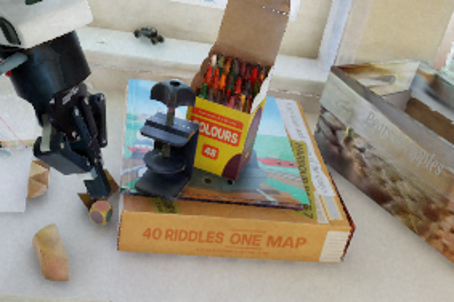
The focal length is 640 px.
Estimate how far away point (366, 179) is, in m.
0.85
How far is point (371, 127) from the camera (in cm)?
81.6
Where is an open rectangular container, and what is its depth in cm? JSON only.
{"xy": [401, 159], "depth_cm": 78.9}
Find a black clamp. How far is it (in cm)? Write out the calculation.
Pixel: (170, 161)
Opposite edges: (158, 197), (178, 80)
Span in pixels = sqrt((178 - 158)^2 + (197 - 80)^2) = 119 px
Actual span ≈ 12.1 cm
Distance from the camera = focal length * actual span / span in pixels = 640 * 12.1 / 119 = 65.1 cm
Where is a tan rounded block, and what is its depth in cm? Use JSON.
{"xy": [52, 246], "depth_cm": 63.4}
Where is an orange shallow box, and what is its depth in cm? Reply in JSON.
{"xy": [162, 224], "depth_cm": 66.8}
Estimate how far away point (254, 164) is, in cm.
75.3
